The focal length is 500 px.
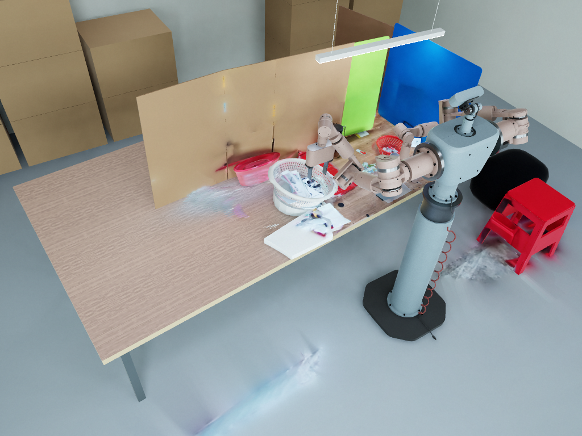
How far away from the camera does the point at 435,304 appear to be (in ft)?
9.765

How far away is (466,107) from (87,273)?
175.6 cm

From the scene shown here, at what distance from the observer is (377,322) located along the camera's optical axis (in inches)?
113.82

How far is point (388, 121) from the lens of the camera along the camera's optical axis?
311.8 cm

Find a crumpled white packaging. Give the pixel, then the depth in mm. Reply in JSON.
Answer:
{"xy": [293, 238], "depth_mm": 2344}

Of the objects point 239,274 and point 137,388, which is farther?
point 137,388

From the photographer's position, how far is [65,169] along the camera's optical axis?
267.0cm

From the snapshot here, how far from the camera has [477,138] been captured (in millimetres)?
2051

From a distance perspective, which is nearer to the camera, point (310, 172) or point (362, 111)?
point (310, 172)

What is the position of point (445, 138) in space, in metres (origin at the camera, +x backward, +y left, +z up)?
(-2.039, -0.636, 0.326)

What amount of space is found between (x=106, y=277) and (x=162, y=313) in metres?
0.331

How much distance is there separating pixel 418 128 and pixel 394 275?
104.5cm

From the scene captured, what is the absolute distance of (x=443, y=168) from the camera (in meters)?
2.032

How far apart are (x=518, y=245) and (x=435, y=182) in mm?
1197

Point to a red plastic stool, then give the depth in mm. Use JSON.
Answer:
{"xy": [557, 212], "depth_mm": 2978}

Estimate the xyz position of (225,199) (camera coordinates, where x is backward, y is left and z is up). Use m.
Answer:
(-2.558, 0.338, 0.095)

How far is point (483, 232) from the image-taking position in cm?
335.3

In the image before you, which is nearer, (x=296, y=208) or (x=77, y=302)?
(x=77, y=302)

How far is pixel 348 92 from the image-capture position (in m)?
2.752
